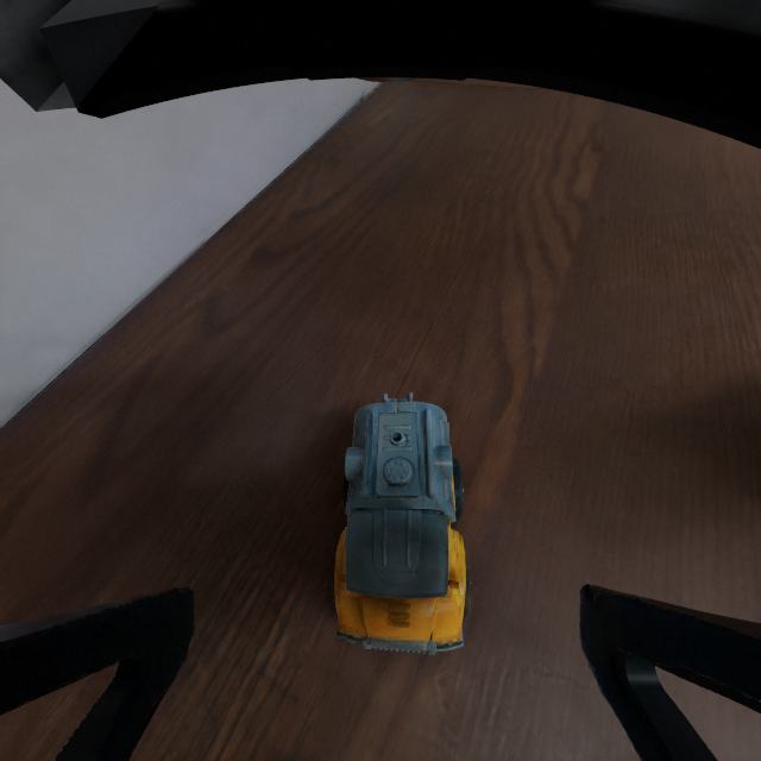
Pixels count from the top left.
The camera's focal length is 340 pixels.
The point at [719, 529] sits 8.0 in from the gripper's fingertips.
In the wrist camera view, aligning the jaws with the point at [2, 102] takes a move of 9.0 in to the left and 8.9 in up.
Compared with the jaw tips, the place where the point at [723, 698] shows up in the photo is lower.
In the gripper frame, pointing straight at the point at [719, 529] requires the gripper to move down.
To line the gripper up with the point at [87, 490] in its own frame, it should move 7.6 in to the left and 0.5 in down.
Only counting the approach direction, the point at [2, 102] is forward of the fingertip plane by 4.6 in.
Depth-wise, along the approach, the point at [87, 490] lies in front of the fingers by 5.6 in.
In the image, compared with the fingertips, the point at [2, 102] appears higher.
